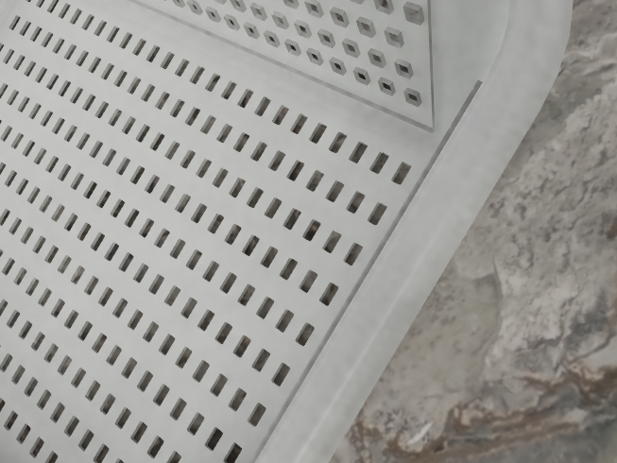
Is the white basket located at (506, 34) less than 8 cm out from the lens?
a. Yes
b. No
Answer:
b. No
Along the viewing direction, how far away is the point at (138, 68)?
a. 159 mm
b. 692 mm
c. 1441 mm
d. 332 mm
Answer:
d. 332 mm
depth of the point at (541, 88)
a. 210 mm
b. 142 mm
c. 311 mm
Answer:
b. 142 mm
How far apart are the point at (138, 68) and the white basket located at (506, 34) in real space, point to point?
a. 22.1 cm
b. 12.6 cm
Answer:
a. 22.1 cm
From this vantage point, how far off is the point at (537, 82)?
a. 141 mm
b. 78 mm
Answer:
a. 141 mm
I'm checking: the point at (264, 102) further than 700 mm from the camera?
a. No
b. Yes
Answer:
a. No
